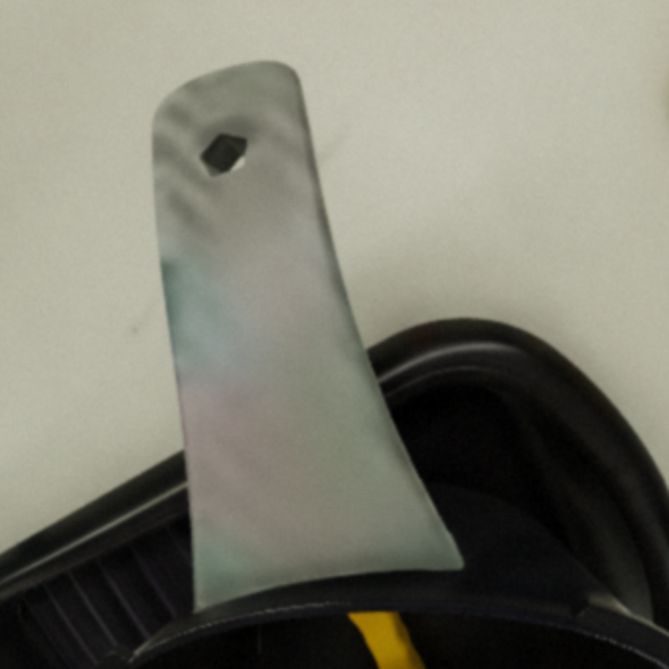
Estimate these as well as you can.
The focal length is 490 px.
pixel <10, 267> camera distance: 5.9 inches
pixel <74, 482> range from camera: 5.7 inches
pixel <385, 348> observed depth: 4.0 inches
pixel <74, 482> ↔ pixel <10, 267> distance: 3.1 inches
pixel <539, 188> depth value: 5.0 inches
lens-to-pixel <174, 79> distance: 5.6 inches
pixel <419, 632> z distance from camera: 4.8 inches
